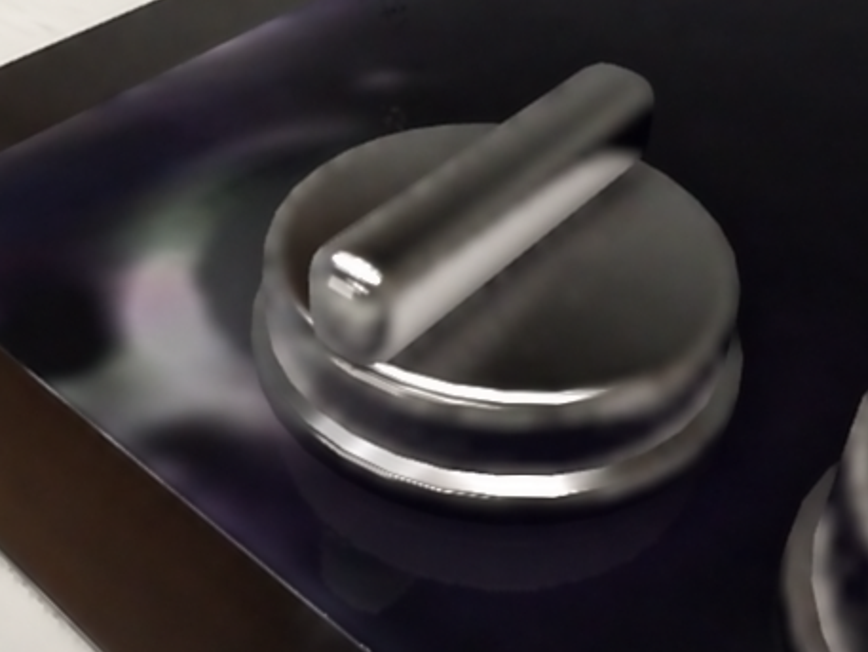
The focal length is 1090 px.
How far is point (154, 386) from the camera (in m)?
0.099
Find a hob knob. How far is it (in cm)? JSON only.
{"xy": [492, 396], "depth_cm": 8.0}
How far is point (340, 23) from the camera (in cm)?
15.9
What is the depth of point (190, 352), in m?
0.102
